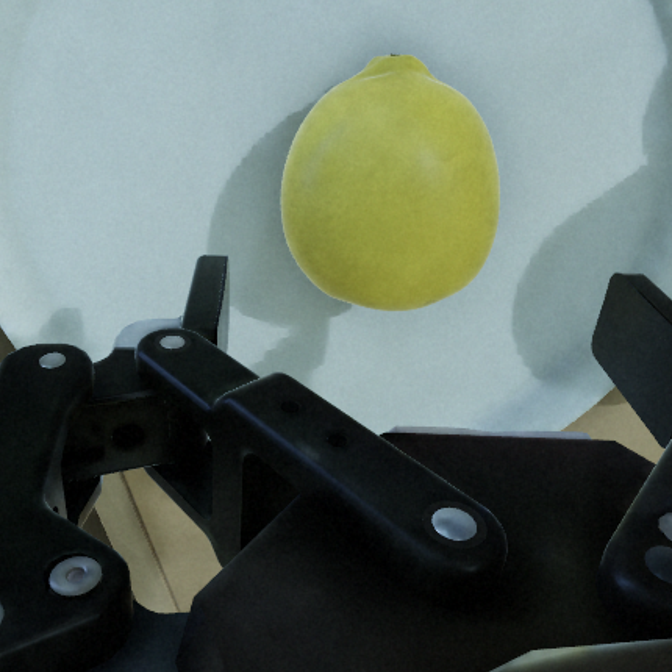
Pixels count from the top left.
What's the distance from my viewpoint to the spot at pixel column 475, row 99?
Roughly 23.7 cm.
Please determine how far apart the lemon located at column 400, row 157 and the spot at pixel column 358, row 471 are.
They're about 12.3 cm apart.
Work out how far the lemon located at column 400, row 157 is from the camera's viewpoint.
Roughly 18.8 cm.
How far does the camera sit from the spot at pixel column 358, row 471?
Estimated at 8.4 cm.
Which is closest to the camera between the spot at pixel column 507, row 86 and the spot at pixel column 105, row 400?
The spot at pixel column 105, row 400 is closer.
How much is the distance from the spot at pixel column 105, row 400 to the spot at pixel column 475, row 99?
About 17.7 cm.
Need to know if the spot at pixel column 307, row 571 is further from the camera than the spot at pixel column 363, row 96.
No
